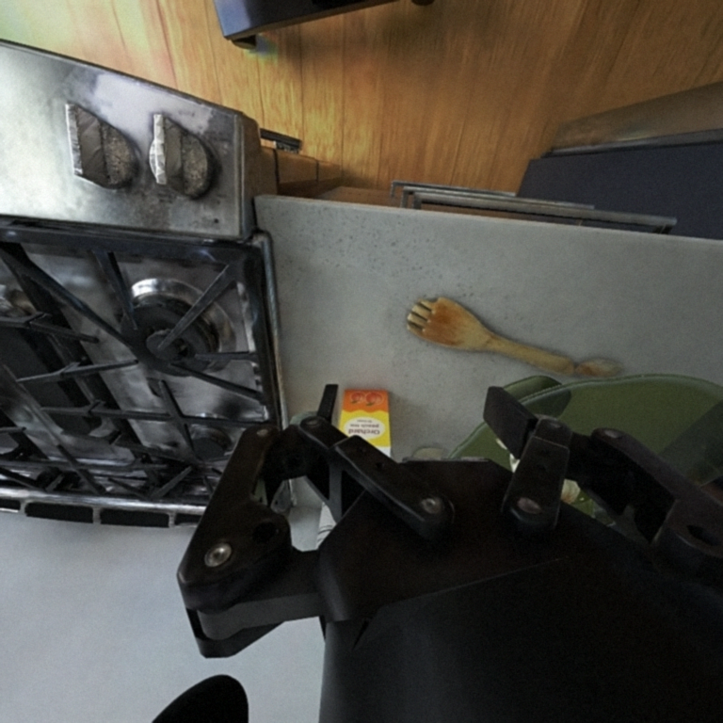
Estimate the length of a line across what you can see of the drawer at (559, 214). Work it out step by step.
Physical span ≈ 33.1 cm
Edges: (412, 199), (673, 226)
Apparent span = √((673 - 412)² + (226 - 199)²) = 262 px
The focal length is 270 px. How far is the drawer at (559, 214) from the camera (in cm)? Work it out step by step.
Depth = focal length · physical span / apparent span = 270 · 33.1 / 262 = 34.1 cm
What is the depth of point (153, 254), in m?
0.269
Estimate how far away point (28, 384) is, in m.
0.432
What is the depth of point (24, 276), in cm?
30.9
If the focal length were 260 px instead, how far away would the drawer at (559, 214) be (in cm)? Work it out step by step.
Depth = focal length · physical span / apparent span = 260 · 33.1 / 262 = 32.8 cm
